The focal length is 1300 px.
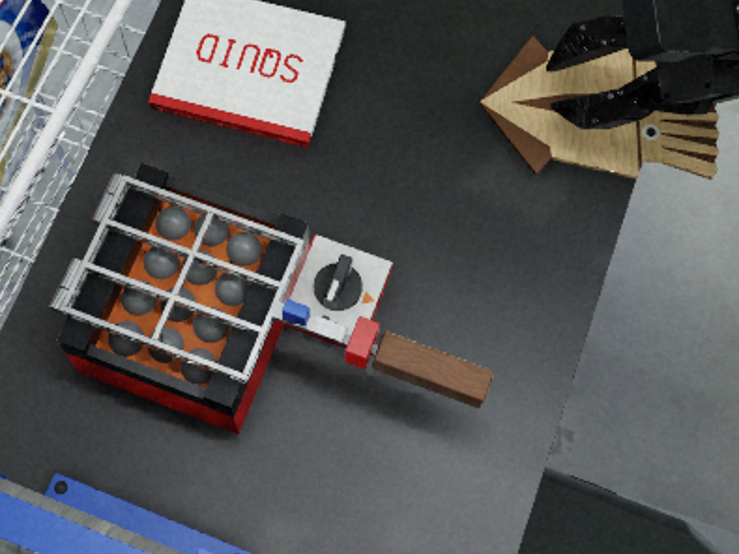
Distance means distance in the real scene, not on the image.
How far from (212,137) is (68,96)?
12.8 centimetres

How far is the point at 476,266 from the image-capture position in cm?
105.3

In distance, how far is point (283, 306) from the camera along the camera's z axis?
3.044 feet

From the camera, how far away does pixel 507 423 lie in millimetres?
1011

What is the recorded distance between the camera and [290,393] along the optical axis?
3.324 feet

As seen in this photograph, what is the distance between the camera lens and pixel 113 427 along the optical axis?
1.000 meters

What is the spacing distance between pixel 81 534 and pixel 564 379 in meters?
0.422

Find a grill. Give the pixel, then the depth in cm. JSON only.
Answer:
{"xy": [418, 371], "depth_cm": 91.0}

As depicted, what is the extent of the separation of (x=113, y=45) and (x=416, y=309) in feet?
4.074

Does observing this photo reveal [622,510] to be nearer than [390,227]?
No

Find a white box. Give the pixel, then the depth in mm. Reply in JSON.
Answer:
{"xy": [219, 79], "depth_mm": 1088}

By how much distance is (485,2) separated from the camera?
44.62 inches

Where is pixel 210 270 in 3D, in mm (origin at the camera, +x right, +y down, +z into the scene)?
(-118, -5, 961)

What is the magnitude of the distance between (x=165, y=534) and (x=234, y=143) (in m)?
0.326

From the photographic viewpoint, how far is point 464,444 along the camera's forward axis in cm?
100.5

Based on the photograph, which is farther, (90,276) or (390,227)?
(390,227)

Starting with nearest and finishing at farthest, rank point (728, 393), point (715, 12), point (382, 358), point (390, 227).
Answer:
1. point (715, 12)
2. point (382, 358)
3. point (390, 227)
4. point (728, 393)

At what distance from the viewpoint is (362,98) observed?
1099 mm

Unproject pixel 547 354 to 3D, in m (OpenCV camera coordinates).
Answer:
(0.139, 0.061, 1.030)
